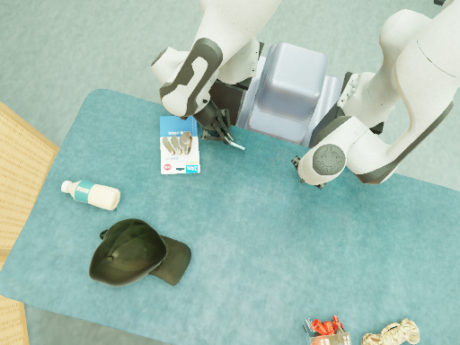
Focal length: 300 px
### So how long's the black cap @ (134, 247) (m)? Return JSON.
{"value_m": 0.246}

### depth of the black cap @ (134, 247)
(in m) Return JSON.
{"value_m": 0.795}

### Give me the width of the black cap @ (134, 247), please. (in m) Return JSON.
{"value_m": 0.158}

